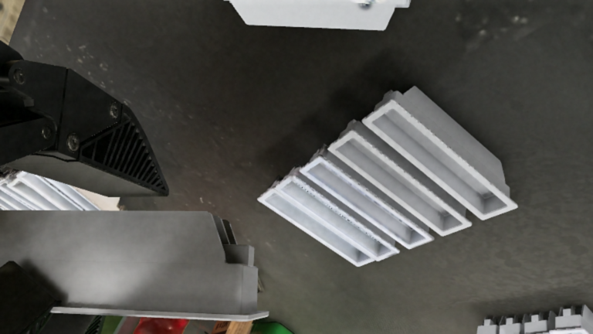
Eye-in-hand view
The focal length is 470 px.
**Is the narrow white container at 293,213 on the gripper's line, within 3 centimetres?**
Nope

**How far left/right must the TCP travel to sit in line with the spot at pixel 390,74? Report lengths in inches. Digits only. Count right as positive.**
4.6

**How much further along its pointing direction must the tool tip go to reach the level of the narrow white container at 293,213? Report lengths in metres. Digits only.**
0.294

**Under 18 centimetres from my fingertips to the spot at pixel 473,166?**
Nope

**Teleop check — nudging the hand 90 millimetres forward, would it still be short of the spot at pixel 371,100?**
Yep

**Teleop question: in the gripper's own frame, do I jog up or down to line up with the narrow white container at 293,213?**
up

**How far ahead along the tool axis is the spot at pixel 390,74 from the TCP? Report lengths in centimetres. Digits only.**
15.7

